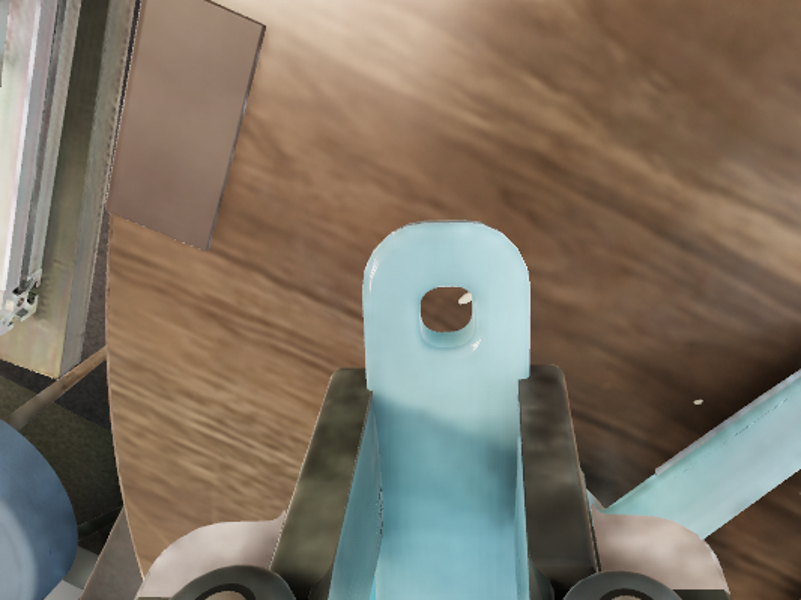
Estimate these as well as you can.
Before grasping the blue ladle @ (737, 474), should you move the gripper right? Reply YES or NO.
YES

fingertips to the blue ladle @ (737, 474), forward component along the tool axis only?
approximately 4.4cm

